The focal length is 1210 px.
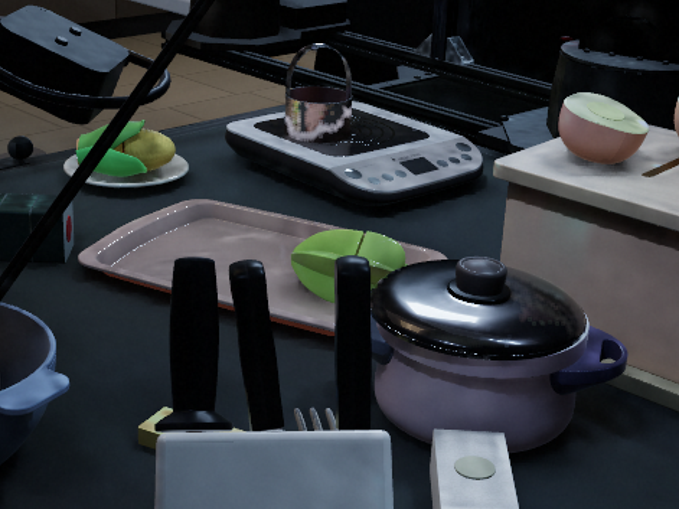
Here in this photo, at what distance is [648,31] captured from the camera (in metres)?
1.009

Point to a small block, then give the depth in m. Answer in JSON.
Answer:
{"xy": [462, 475], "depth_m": 0.552}

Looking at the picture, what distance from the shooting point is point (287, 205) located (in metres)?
0.944

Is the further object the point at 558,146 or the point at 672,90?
the point at 672,90

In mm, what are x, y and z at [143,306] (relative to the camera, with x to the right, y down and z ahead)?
(-123, 32, 761)

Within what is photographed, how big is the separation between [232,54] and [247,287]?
0.988 m

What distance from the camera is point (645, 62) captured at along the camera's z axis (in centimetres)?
100.8

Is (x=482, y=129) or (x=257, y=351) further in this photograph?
(x=482, y=129)

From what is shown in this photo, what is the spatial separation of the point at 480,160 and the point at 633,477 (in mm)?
440

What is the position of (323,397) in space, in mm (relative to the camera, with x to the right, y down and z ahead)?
(-9, 78, 663)

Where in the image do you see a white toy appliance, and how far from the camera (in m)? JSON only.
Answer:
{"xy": [356, 169], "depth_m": 0.938}

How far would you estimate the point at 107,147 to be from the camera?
5.49 inches

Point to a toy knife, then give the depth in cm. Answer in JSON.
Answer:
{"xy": [345, 325], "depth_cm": 37.7}

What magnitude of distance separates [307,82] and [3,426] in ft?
2.545

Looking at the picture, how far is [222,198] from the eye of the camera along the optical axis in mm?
953

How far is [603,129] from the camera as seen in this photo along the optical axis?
0.687 meters

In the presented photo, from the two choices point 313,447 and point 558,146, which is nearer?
point 313,447

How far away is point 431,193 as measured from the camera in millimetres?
986

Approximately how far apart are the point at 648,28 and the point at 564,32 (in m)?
0.258

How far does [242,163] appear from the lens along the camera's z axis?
1.036 meters

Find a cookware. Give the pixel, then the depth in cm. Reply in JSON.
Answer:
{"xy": [547, 320], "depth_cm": 60.7}
